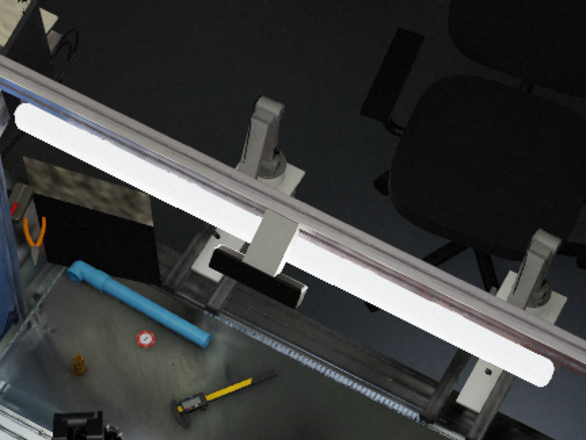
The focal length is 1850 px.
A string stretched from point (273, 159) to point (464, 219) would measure 64 cm.
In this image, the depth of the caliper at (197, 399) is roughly 389 cm.
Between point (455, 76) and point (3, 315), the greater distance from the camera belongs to point (455, 76).
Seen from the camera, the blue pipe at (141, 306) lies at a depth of 398 cm.
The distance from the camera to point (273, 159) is 407 cm.
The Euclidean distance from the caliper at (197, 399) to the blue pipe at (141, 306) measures 25 cm.
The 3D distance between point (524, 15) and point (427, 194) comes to 49 cm.
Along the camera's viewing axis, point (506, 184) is 455 cm out.
